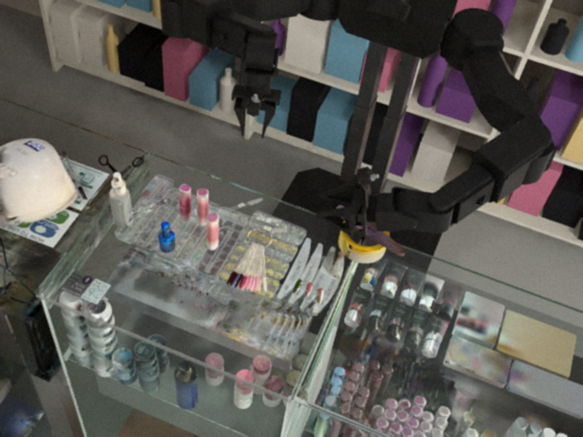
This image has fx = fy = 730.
Estimate how far from the lens the nail color swatch ring near 250,266 is. (in feet) Answer in JSON.
Answer: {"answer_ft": 5.1}
which one is more distant the white spray bottle near 120,221 or pixel 571,118
Answer in JSON.
Answer: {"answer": "pixel 571,118"}
I want to know how far pixel 418,128 is from the white spray bottle near 120,221. (in feet) Answer in JSON.
Answer: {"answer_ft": 6.1}
Find the depth of the blue polish bottle near 167,248. (in feet) Answer in JSON.
Answer: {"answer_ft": 5.1}
Give the depth of the printed paper sheet near 91,181 relative to the camera. (in feet) Answer in JSON.
Answer: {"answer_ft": 5.5}
Estimate the distance from the camera to the leaflet near 42,230. (in feet) Answer in JSON.
Answer: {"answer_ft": 5.2}
